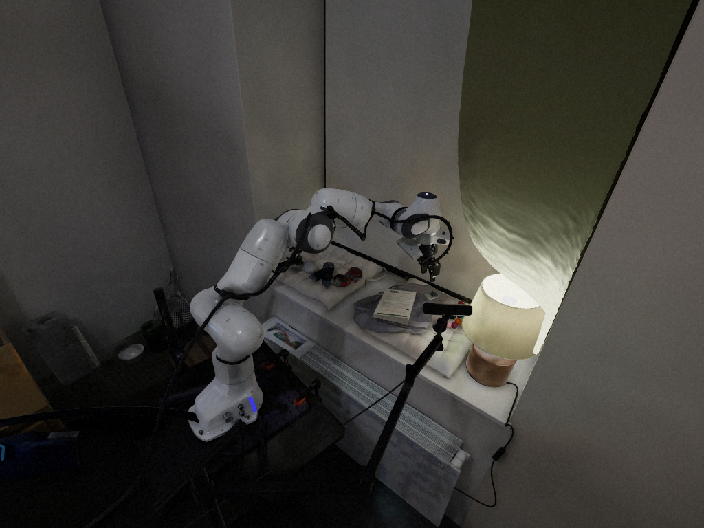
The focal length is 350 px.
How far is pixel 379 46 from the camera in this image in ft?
4.464

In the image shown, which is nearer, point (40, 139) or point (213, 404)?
point (213, 404)

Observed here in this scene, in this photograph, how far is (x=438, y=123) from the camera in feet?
4.380

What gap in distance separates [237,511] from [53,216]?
6.005 ft

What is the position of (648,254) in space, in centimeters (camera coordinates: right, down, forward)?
(61.7, -1.9, 72.2)

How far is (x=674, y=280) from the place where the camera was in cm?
71.1

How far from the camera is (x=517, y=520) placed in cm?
126.6

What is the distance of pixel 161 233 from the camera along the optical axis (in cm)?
232.7

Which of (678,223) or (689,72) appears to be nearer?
(689,72)

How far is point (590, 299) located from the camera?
2.703 feet

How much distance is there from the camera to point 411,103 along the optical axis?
4.497 feet

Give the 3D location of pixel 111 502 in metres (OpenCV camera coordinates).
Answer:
(-0.606, 0.601, 0.876)

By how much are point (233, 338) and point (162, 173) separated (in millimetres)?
1556

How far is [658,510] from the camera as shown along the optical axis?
92.0cm

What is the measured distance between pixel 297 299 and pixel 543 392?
3.393ft

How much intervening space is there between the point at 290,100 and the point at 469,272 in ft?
3.524

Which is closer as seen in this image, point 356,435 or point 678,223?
point 678,223
